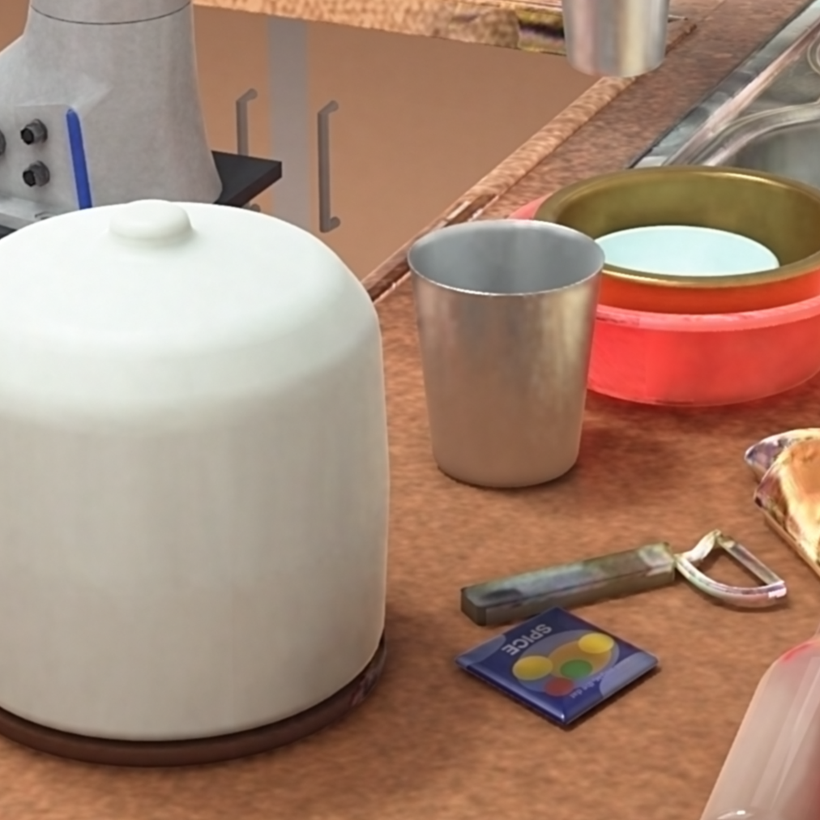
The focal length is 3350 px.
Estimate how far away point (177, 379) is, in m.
1.569
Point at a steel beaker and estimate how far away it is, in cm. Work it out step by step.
Pixel: (527, 309)
Edge pixels: (506, 219), (506, 486)
Span in the image = 486 − 219 = 267 px
True span ≈ 15.9 cm
Distance from the camera = focal length × true span / span in the image = 3350 × 15.9 / 267 = 199.5 cm
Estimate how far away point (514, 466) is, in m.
1.906
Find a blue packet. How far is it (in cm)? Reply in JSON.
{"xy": [571, 650], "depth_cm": 172.6}
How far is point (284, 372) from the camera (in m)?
1.587
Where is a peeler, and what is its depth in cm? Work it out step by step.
Pixel: (566, 591)
Edge pixels: (460, 590), (761, 563)
Span in the image = √((761 − 460)² + (590 − 563)²) = 302 px
True span ≈ 16.7 cm
Distance from the camera = focal length × true span / span in the image = 3350 × 16.7 / 302 = 185.2 cm
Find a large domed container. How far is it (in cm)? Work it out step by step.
Pixel: (85, 364)
Edge pixels: (150, 200), (169, 767)
Span in the image = √((169 − 150)² + (767 − 200)²) = 567 px
True span ≈ 27.7 cm
Distance from the camera = focal length × true span / span in the image = 3350 × 27.7 / 567 = 163.7 cm
